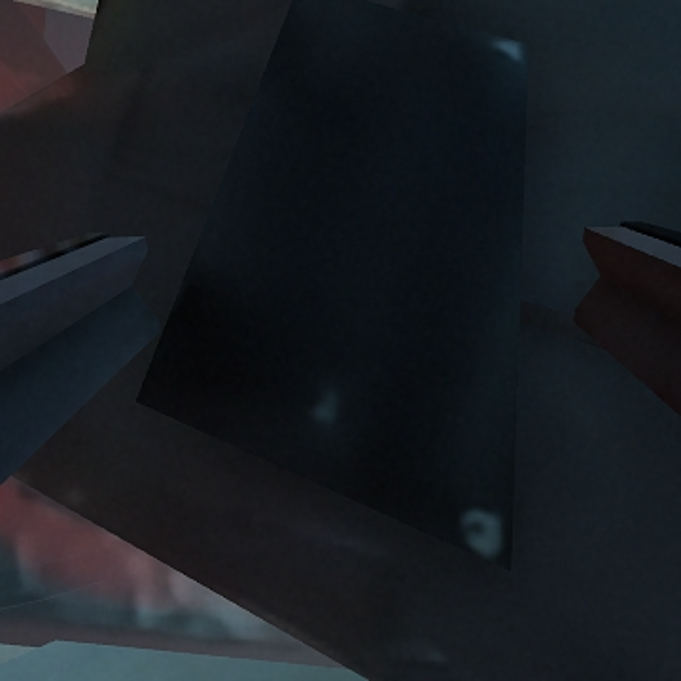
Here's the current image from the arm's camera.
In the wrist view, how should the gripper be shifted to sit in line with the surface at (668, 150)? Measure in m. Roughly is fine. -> Slide 0.09 m to the right and 0.02 m up.
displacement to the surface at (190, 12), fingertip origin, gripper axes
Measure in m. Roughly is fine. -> 0.06 m to the left, 0.06 m up and 0.07 m forward in the gripper frame.
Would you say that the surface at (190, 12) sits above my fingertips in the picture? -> Yes.
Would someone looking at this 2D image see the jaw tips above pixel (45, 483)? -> Yes.
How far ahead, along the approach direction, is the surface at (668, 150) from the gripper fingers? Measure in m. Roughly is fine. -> 0.05 m from the fingertips.
